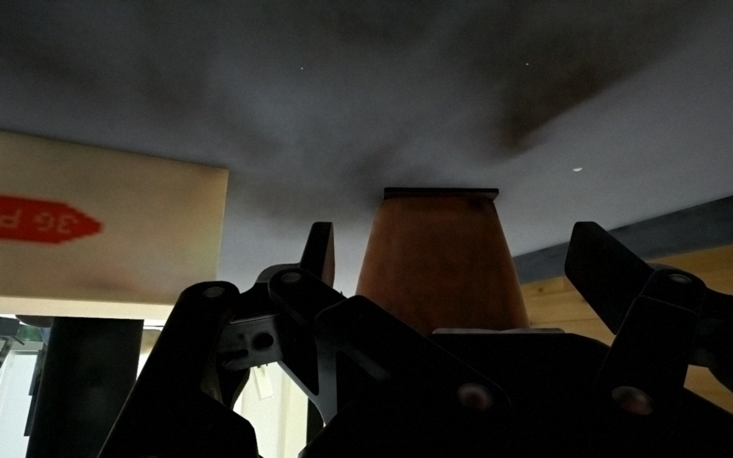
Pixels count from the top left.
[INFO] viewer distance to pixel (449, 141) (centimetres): 15.6
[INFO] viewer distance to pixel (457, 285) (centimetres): 18.1
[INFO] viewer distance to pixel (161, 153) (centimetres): 16.9
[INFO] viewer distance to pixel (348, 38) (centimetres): 10.6
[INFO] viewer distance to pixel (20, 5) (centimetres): 9.7
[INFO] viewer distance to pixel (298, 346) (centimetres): 11.4
